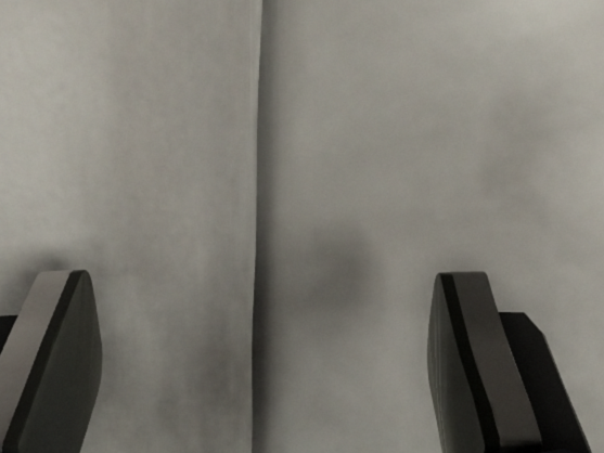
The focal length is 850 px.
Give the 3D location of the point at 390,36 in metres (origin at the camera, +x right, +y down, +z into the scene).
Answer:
(0.013, -0.029, 0.128)

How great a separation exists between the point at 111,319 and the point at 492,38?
7.7cm

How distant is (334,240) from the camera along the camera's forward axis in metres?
0.15

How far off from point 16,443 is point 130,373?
5.6 centimetres

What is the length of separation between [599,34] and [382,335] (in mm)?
66

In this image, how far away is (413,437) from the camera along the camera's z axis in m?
0.17

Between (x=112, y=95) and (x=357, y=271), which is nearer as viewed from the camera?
(x=112, y=95)

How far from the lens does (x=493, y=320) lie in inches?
4.48

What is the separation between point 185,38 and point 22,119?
0.03 meters

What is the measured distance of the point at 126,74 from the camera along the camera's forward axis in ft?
0.40

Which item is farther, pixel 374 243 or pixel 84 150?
pixel 374 243

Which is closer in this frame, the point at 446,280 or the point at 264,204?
the point at 446,280

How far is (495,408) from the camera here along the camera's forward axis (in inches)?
3.93

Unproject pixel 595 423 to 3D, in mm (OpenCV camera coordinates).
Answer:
(60, 40, 174)

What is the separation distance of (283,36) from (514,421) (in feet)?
0.21

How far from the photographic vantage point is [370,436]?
0.17 metres

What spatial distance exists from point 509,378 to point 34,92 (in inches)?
3.00

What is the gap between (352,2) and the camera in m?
0.12

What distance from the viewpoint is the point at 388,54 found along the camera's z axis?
0.424 ft

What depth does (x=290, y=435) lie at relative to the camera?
173 millimetres

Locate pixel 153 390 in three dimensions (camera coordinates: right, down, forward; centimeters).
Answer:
(-2.7, 3.0, 15.3)
